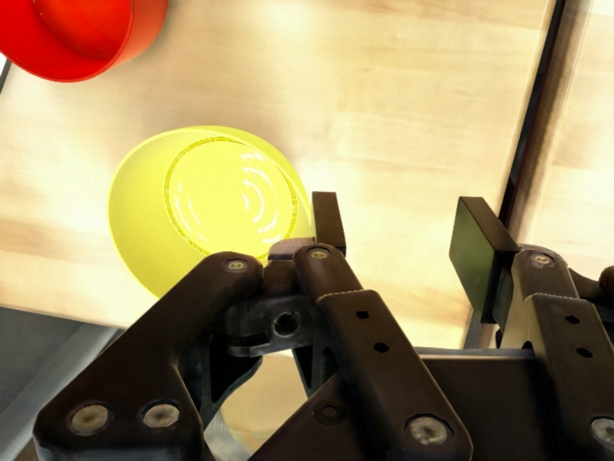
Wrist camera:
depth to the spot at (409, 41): 29.0 cm.
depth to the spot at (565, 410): 8.0 cm.
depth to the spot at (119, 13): 30.7 cm.
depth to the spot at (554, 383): 8.6 cm.
